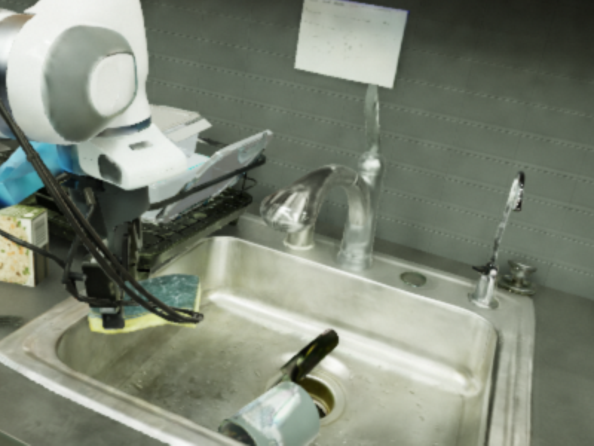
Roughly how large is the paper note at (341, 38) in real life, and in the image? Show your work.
True size ≈ 17.8 cm
Edge pixels: (300, 30), (402, 50)
Apparent size = √((402 - 300)² + (50 - 30)²) = 104 px
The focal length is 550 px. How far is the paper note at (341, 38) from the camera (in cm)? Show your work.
Distance from the camera = focal length · true size / apparent size = 550 · 17.8 / 104 = 94.1 cm
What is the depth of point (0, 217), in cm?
65.8
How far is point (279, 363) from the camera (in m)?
0.82
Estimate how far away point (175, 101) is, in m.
1.06
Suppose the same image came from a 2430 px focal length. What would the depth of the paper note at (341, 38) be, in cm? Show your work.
Distance from the camera = focal length · true size / apparent size = 2430 · 17.8 / 104 = 415.9 cm
